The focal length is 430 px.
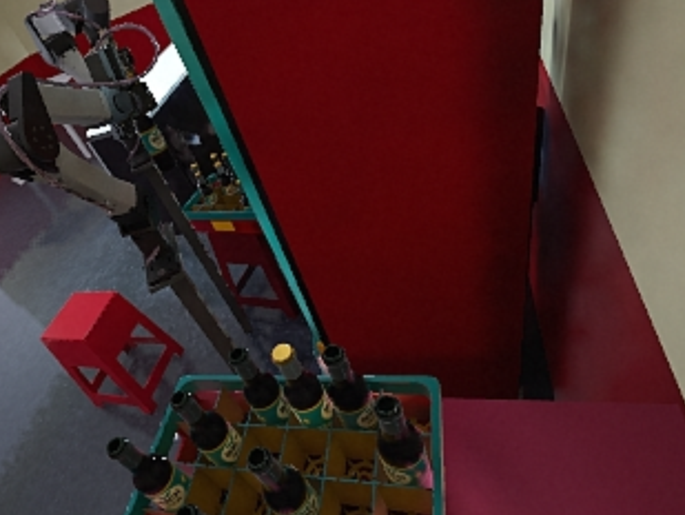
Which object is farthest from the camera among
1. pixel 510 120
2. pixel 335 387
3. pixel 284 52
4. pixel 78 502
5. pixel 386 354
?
pixel 78 502

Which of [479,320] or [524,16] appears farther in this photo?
[479,320]

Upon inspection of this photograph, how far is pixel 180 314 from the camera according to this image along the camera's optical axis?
2157 millimetres

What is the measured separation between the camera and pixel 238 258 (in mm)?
1820

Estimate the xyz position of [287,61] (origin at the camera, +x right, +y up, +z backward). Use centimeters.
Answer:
(-9.9, 33.5, -77.4)

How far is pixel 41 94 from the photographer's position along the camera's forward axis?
59.3cm

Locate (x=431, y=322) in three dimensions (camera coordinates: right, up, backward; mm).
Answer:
(232, -180, -1211)

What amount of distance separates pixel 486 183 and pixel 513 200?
0.068m

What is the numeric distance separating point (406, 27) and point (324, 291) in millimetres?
645

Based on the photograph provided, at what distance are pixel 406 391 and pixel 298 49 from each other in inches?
22.70

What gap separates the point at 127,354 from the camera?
6.655ft

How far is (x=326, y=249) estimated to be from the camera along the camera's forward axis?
1.067 m

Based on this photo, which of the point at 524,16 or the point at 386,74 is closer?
the point at 524,16

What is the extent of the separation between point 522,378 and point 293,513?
48.90 inches

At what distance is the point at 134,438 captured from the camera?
1.651 m

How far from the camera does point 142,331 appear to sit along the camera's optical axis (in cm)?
212.5

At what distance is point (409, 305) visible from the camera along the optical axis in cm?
117.2
